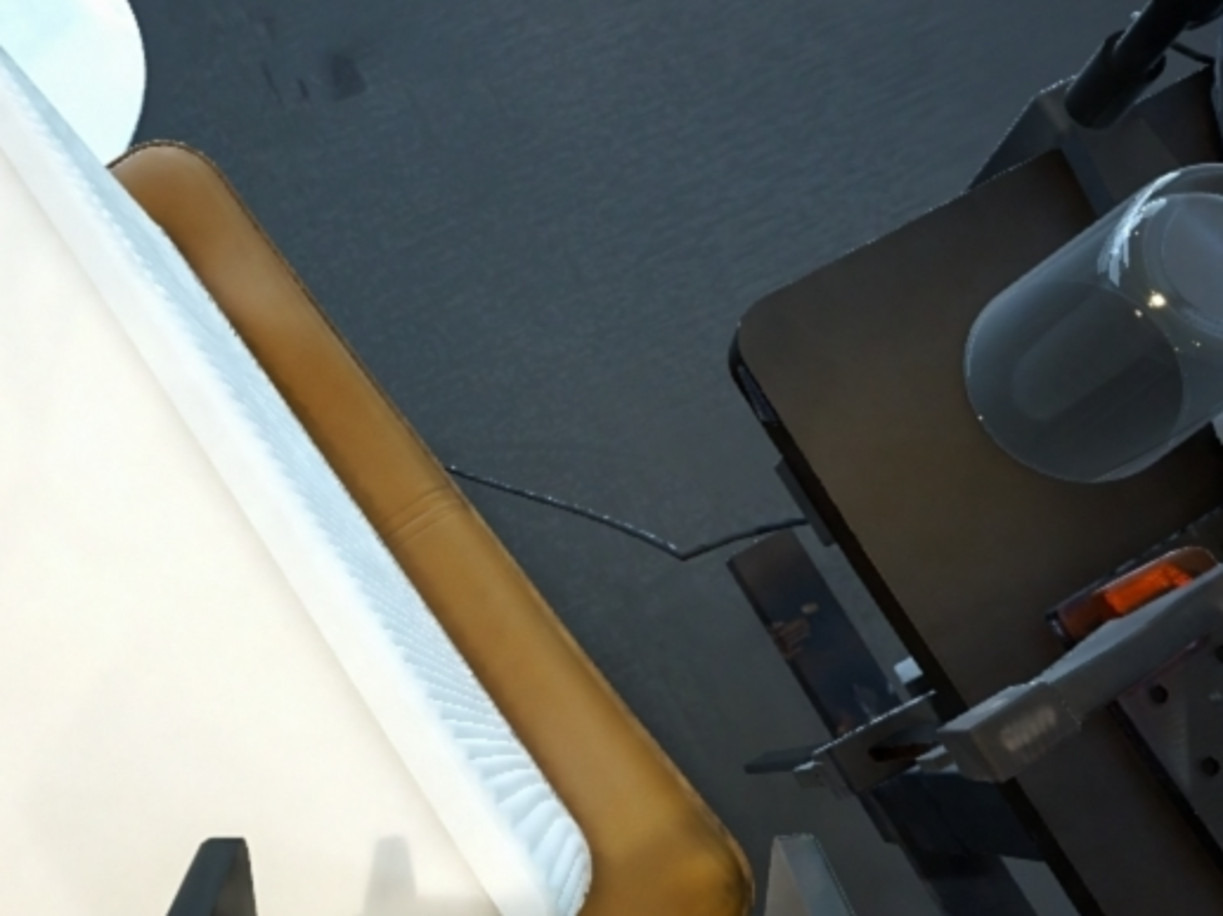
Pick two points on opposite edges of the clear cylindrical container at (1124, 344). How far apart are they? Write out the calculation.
True span ~ 6.5 cm
Edges: (1085, 229), (1220, 412)
Span in the image = sqrt((1220 - 1085)**2 + (412 - 229)**2) = 227 px
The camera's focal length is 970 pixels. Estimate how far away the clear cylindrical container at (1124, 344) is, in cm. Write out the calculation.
Distance from the camera = focal length * true span / span in the image = 970 * 6.5 / 227 = 27.8 cm
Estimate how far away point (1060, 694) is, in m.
0.27
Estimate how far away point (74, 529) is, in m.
0.26
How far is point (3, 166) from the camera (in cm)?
28.5
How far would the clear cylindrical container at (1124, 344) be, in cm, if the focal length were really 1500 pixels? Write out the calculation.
Distance from the camera = focal length * true span / span in the image = 1500 * 6.5 / 227 = 43.0 cm
